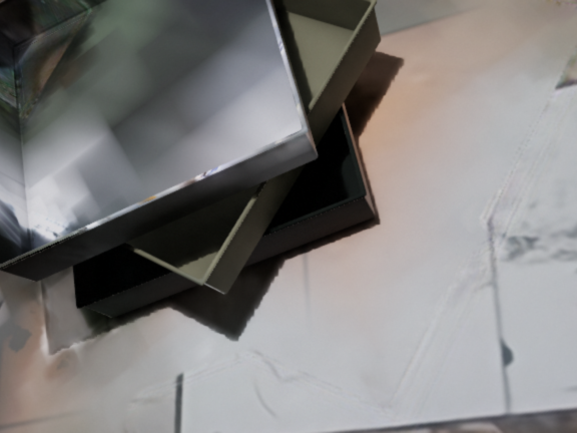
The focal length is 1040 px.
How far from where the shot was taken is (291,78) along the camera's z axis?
1.14m

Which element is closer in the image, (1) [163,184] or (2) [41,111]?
(1) [163,184]

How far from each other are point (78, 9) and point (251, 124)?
0.36 meters

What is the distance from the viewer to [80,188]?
1286 millimetres

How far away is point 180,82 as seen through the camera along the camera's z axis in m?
1.30

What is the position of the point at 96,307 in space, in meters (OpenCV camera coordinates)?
(-0.245, 0.116, 1.328)

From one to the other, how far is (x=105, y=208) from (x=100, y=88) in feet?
0.60

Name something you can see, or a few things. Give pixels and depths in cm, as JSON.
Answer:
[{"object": "metal baking tray", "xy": [153, 102], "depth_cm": 130.0}]

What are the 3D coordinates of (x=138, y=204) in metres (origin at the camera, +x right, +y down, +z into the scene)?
(-0.165, -0.013, 1.145)

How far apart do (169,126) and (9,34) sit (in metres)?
0.32

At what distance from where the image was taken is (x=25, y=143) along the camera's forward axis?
4.464 feet

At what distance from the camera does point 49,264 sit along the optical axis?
3.998 ft

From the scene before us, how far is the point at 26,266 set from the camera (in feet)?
3.96

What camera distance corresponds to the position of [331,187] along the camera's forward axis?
1.32 m

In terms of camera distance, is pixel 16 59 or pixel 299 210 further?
pixel 16 59

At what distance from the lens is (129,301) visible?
1335mm

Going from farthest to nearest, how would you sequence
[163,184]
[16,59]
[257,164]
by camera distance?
1. [16,59]
2. [163,184]
3. [257,164]

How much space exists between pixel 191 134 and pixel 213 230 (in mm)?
120
